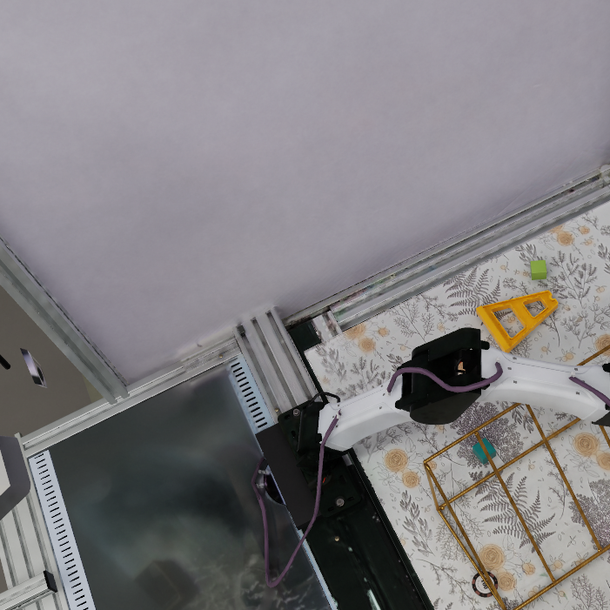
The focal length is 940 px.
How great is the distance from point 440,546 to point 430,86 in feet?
2.35

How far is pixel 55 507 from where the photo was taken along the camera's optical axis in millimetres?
1639

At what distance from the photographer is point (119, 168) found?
4.322 feet

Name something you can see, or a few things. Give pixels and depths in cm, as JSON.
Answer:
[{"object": "gold wire rack", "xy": [496, 593], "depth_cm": 138.7}]

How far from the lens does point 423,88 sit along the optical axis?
4.739 feet

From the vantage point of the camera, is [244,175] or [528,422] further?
[528,422]

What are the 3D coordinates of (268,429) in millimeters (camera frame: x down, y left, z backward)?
(212, 62, -1607)

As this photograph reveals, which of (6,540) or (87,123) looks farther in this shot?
(6,540)

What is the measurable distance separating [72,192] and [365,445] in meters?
0.64

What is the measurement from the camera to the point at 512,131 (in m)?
1.63

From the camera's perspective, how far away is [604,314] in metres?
1.62

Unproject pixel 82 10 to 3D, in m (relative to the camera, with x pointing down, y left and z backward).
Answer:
(-0.343, 0.259, -1.089)

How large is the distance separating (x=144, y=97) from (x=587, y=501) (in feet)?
2.95

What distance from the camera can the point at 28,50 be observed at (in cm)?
110.3

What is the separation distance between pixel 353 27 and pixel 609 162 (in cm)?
75.4

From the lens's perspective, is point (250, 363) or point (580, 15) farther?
point (250, 363)

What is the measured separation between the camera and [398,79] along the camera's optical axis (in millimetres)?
1406

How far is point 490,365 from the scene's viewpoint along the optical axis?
1199 mm
